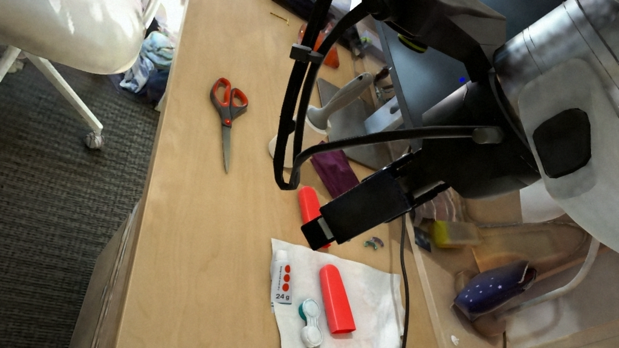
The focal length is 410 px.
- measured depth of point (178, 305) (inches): 19
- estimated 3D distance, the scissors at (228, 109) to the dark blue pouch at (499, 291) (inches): 23
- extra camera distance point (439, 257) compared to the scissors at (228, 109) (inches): 6
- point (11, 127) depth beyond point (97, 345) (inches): 20
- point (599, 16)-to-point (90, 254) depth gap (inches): 41
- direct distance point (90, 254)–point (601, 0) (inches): 52
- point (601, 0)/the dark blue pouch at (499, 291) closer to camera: point (601, 0)
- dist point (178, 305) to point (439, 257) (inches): 24
